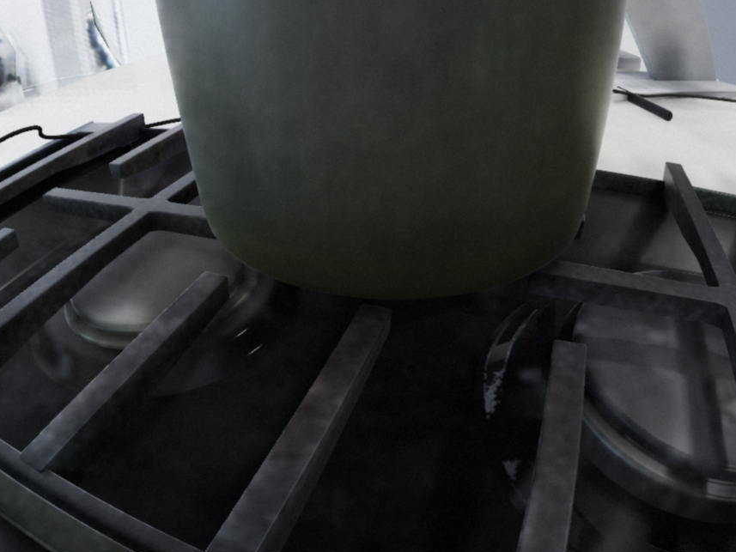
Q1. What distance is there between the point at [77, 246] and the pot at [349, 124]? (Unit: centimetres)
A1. Around 24.6 centimetres.

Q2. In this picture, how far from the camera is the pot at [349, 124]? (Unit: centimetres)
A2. That's 11.9 centimetres.

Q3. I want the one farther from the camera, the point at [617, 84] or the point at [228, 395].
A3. The point at [617, 84] is the farther one.

